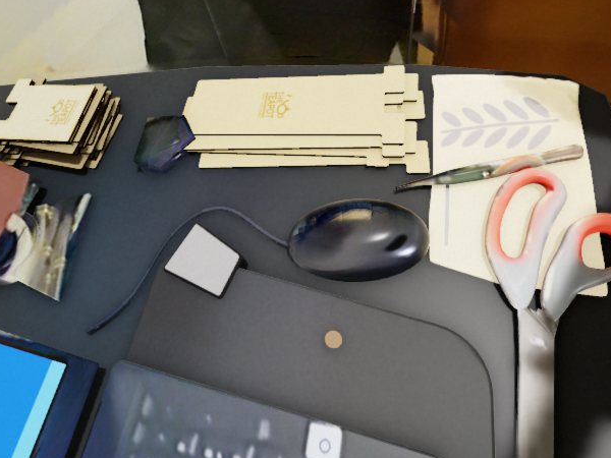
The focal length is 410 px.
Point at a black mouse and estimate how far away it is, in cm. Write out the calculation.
Pixel: (387, 237)
Endpoints: (288, 240), (429, 240)
Size in the image = 429 - 288 = 141 px
True size ≈ 10.8 cm
Depth = focal length × true size / size in the image = 410 × 10.8 / 141 = 31.4 cm
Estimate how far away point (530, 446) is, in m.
0.25
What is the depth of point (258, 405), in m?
0.27
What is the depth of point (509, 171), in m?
0.33
